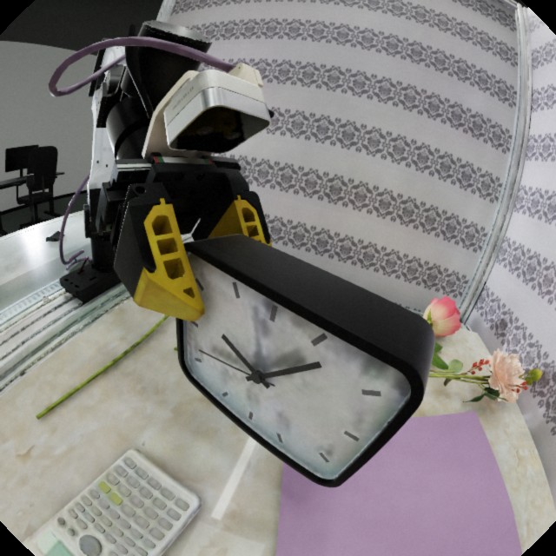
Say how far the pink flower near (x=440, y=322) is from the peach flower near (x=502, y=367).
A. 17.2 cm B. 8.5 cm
A. 17.2 cm
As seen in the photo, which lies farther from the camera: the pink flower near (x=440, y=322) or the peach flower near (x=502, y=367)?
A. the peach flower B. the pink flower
B. the pink flower
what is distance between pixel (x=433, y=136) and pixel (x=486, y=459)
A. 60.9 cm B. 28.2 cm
A. 60.9 cm
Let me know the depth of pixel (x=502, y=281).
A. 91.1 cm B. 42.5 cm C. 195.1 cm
B. 42.5 cm
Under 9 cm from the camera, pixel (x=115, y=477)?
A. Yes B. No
B. No
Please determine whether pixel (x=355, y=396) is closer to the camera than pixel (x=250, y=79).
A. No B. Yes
B. Yes
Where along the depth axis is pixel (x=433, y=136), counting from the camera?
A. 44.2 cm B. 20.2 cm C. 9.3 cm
A. 44.2 cm
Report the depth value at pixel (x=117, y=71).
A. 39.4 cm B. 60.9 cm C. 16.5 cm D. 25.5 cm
C. 16.5 cm
